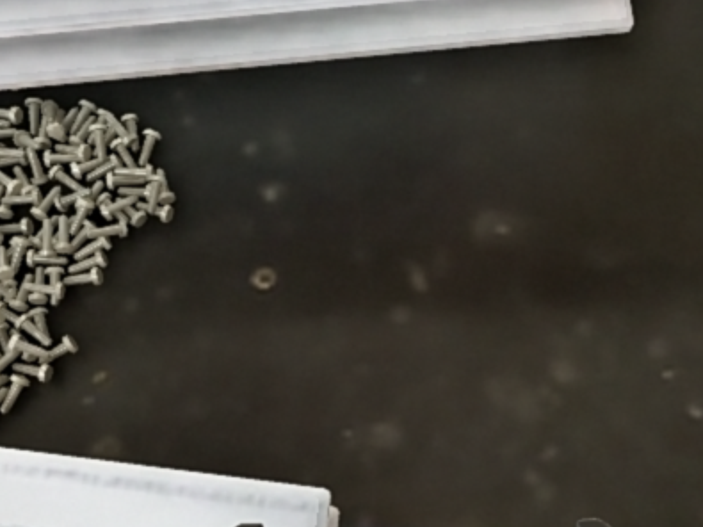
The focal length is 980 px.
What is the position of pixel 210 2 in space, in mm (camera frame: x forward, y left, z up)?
(200, 28, 52)

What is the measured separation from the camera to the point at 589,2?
8.54 inches

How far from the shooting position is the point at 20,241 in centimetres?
23.2

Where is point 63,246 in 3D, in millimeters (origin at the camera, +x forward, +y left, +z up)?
(233, 66, 4)

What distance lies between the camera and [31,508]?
0.165 meters

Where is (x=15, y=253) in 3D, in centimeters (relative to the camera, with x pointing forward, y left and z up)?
(23.3, 7.7, 0.2)

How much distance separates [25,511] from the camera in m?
0.165

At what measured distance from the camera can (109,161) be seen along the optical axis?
0.794ft

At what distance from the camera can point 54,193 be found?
0.241 m

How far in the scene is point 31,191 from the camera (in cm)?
24.0

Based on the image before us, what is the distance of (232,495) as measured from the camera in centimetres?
16.3

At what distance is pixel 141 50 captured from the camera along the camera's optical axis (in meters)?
0.219
